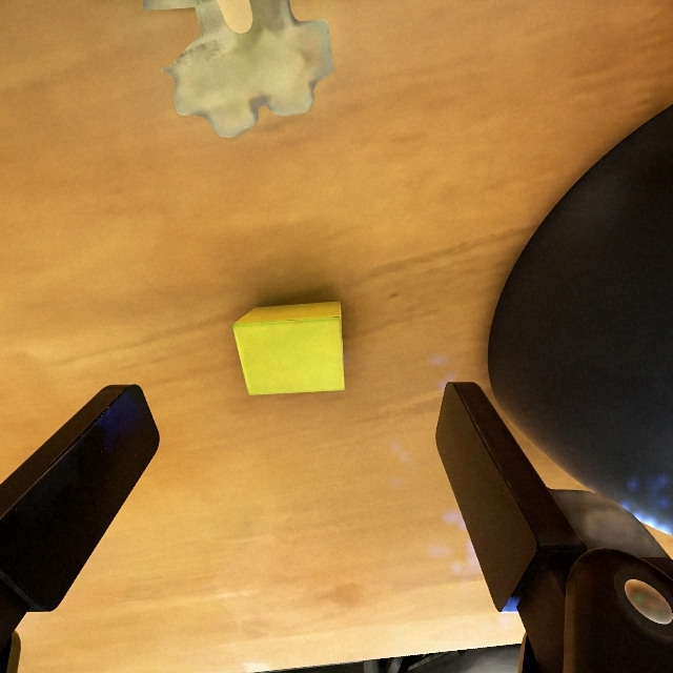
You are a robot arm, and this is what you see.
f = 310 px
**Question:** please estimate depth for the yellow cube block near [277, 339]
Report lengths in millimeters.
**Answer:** 97 mm

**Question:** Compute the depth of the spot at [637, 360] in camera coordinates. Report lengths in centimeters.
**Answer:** 7.9 cm

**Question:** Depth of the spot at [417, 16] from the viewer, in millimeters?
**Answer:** 83 mm

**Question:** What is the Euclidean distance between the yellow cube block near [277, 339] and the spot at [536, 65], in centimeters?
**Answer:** 11.0 cm

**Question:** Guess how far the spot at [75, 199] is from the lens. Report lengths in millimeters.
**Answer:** 103 mm

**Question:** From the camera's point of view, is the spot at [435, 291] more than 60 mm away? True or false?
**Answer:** true

